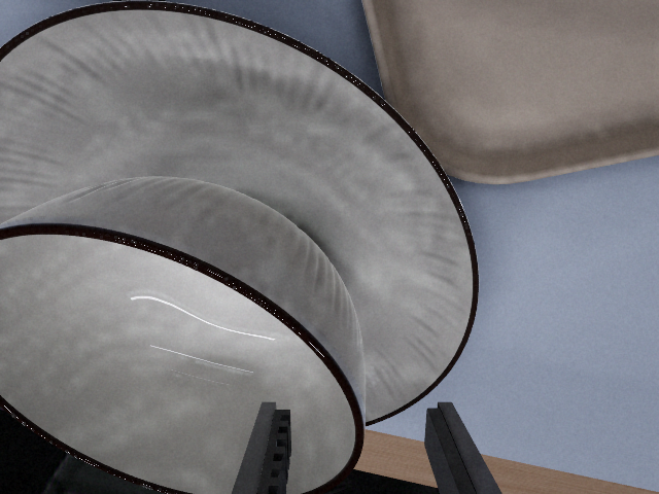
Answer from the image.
What's the length of the vector from the spot at (308, 483) to the spot at (486, 203)? (Unit: mm) Leave out the unit. Answer: 111
Of the two, the spot at (308, 483) and the spot at (538, 352), which one is farther back? Answer: spot at (538, 352)
Say the depth of the spot at (189, 225). (Unit: mm) Leave out the unit. Answer: 79
Estimate how far from the lens the spot at (486, 203) is. (Unit: mm) Leave out the unit. Answer: 133
am i right that the spot at (145, 4) is further from camera than the spot at (127, 174)
(Y/N) Answer: N.
Tell me the distance from the viewpoint to the spot at (221, 325). (Unit: mm) Leave out the unit. Answer: 166
